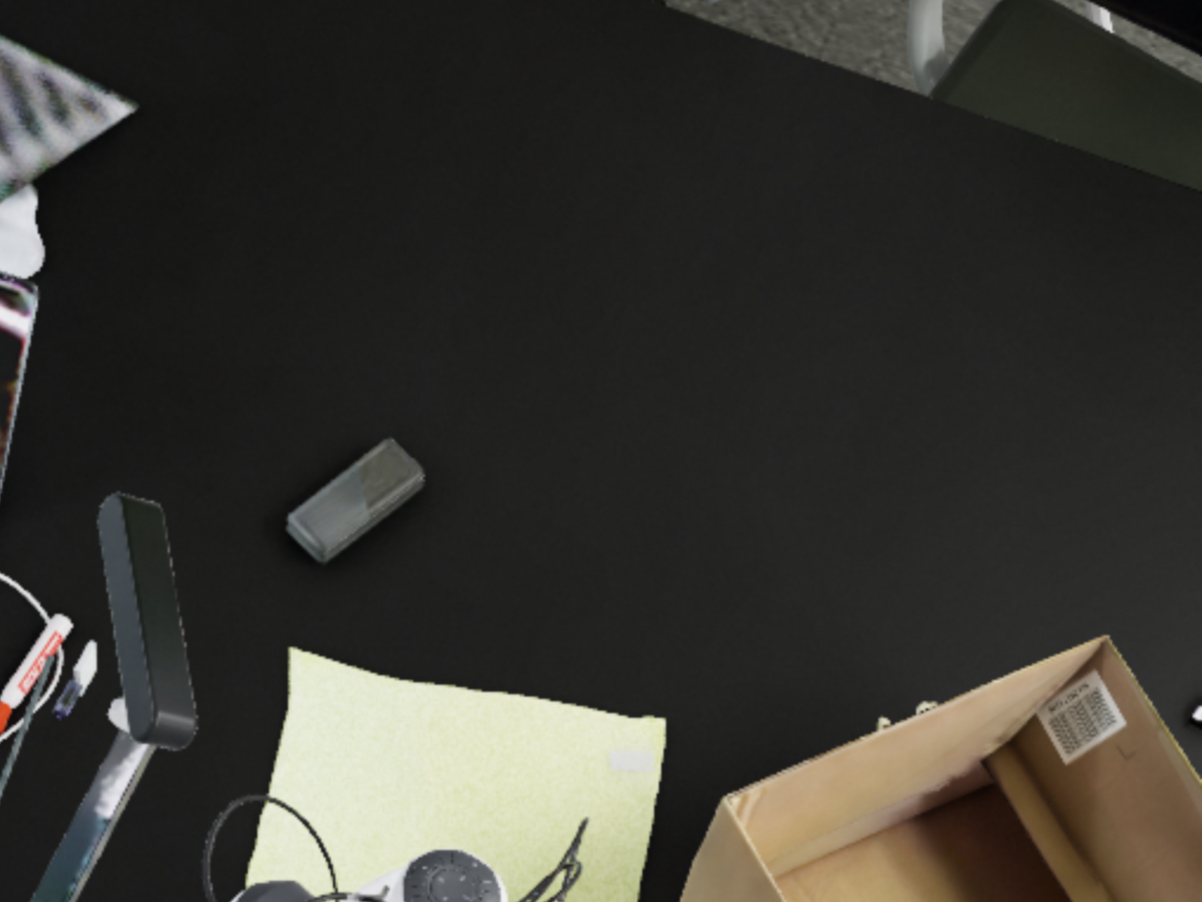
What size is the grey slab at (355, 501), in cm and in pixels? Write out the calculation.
Physical size ≈ 12.9 cm
Edges: (300, 545), (411, 458)
Apparent size = √((411 - 300)² + (545 - 458)²) = 141 px
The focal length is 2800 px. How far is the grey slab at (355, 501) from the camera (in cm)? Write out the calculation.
Distance = focal length × physical size / apparent size = 2800 × 12.9 / 141 = 256.2 cm
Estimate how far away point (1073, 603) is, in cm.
251.4
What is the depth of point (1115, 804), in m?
2.215
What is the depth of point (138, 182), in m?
2.646
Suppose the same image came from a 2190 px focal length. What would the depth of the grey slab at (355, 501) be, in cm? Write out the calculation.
Distance = focal length × physical size / apparent size = 2190 × 12.9 / 141 = 200.4 cm
